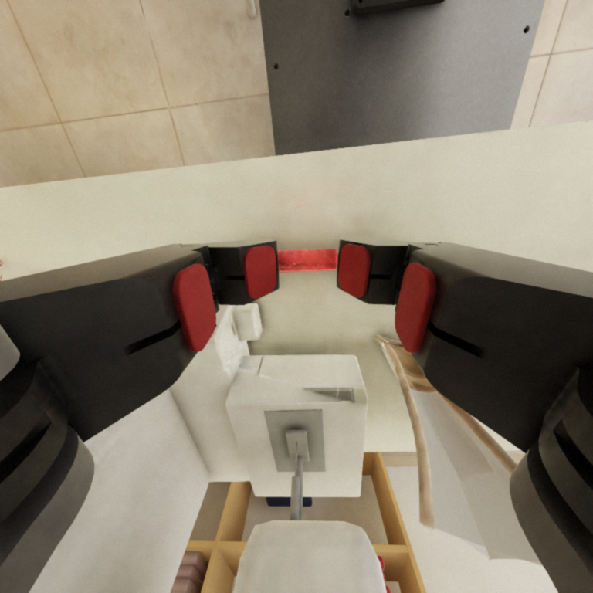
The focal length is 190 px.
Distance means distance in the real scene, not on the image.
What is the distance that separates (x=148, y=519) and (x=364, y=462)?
5.524 feet

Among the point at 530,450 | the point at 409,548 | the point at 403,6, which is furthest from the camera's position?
the point at 409,548

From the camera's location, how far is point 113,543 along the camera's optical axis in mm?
125

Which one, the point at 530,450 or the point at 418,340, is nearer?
the point at 530,450

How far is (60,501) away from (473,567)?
2018 mm

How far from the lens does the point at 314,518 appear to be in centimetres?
125.6

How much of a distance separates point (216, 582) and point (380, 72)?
194.0 centimetres

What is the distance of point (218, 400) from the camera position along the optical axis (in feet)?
0.62

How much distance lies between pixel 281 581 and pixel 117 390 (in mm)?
113

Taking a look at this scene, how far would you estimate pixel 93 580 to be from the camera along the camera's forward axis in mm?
113

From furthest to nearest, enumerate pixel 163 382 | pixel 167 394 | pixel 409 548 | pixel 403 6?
pixel 409 548, pixel 403 6, pixel 167 394, pixel 163 382

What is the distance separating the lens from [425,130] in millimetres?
418

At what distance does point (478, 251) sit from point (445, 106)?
0.55m

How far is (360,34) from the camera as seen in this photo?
1.199 feet

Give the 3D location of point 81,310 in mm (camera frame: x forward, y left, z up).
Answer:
(46, 52, -3)

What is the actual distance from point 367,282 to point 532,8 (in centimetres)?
67.8

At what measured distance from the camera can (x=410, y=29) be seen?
1.184ft

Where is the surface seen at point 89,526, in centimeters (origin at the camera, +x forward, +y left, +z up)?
(11.3, 12.3, -13.6)

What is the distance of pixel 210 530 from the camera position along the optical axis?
1.25m

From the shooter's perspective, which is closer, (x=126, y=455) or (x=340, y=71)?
(x=126, y=455)

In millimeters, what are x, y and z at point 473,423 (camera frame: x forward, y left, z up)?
(109, -101, -72)

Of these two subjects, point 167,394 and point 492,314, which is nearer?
point 492,314

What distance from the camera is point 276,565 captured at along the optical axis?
0.09 metres
